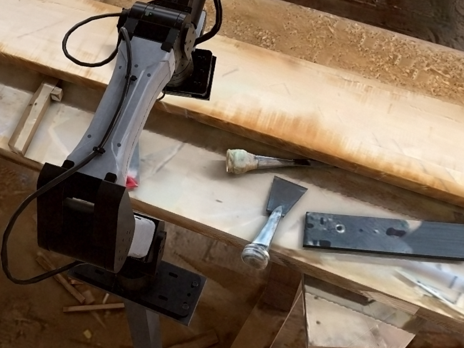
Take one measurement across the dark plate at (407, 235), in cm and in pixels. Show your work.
True size: about 6.4 cm
Opposite edges: (385, 254), (388, 218)
Size in pixels = sqrt((388 - 385)^2 + (254 - 218)^2) = 36 px
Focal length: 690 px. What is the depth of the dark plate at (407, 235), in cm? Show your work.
Distance = focal length * true size / size in pixels = 690 * 6.4 / 36 = 122.7 cm
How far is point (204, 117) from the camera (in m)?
1.28
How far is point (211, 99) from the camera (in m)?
1.29
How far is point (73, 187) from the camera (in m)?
0.72
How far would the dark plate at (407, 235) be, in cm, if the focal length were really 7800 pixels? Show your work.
Distance = focal length * true size / size in pixels = 7800 * 6.4 / 36 = 1386.7 cm
